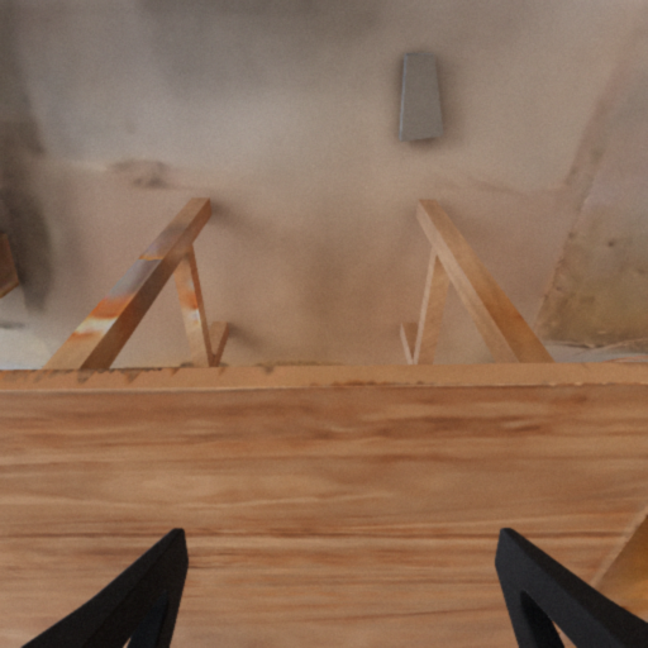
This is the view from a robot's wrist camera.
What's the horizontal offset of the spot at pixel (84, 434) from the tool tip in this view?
Left: 114 mm.

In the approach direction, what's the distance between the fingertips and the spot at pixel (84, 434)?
Around 69 mm.

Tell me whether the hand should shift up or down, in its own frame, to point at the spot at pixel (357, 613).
Down.

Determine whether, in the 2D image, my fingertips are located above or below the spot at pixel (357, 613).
Above.

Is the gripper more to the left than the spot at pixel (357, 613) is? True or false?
True.

